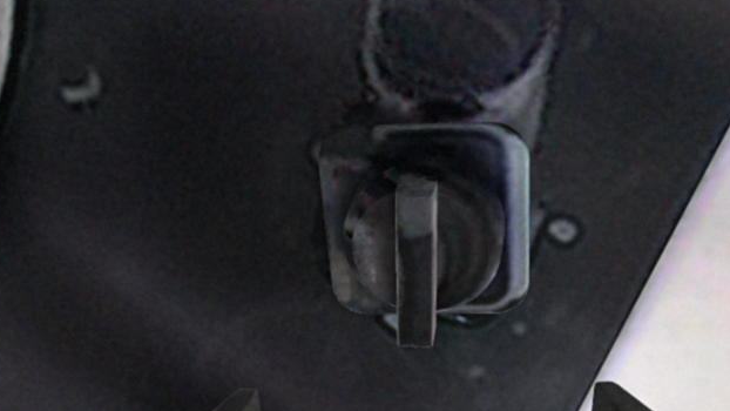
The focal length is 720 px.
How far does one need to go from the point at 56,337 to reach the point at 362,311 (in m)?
0.093

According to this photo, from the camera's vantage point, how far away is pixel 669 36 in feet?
0.499

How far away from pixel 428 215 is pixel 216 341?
8.8cm

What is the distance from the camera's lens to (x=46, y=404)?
0.229 m

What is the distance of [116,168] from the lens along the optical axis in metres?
0.191

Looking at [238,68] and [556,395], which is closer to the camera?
[238,68]

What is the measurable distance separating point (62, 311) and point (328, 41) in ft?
0.370

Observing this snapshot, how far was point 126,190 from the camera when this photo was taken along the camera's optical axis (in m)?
0.193

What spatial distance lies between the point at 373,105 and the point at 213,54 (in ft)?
0.131

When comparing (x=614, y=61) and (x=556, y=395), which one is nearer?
(x=614, y=61)

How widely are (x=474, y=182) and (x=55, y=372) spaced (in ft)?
0.466

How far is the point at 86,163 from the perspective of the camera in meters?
0.192

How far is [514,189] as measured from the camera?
6.72 inches

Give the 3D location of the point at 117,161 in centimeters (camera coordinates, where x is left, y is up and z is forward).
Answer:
(6.3, 1.1, 19.0)

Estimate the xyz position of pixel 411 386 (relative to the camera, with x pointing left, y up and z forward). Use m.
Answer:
(-0.013, -0.050, 0.202)

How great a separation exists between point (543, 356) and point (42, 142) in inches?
5.58

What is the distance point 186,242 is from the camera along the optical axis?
19.6 cm

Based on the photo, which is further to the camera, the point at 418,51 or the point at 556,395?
the point at 556,395

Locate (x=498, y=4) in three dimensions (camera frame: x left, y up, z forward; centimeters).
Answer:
(-2.9, 4.4, 15.6)

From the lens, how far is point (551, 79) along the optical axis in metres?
0.161

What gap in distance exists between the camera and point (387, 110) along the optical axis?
17.1cm
